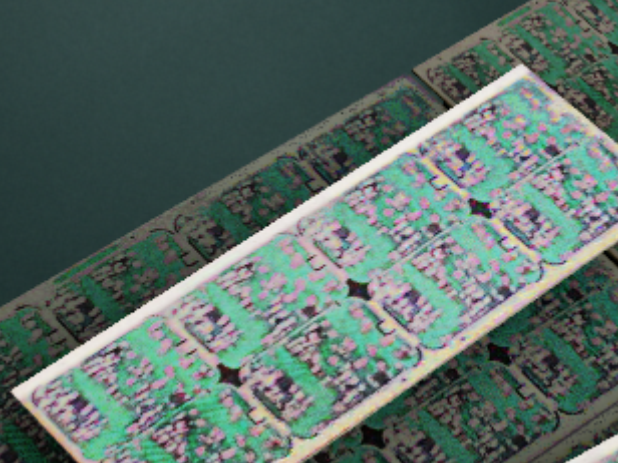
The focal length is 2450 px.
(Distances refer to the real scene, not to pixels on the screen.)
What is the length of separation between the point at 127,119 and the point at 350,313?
383 mm

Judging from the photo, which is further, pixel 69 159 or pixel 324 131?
pixel 69 159

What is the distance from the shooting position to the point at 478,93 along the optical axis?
1.123m

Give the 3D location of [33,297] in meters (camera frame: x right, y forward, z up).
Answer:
(-0.120, 1.076, -0.029)

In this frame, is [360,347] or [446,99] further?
[446,99]

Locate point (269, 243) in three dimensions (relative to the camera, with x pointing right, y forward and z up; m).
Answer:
(-0.017, 1.064, -0.005)

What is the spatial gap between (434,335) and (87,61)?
0.447 metres

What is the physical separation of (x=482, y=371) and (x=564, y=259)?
61 millimetres

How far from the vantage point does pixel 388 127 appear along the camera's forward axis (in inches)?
45.06

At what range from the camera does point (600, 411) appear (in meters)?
1.047

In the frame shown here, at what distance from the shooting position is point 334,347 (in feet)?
3.381

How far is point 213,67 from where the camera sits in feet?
4.657

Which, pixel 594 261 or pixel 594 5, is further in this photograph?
pixel 594 5

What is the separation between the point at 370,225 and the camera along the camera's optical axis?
1.072 meters

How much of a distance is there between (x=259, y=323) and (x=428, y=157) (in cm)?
12.0

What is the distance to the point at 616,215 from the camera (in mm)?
1080

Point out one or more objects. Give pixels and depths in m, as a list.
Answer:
- green circuit board (384, 263): 1.059 m

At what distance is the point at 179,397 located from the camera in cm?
101.2
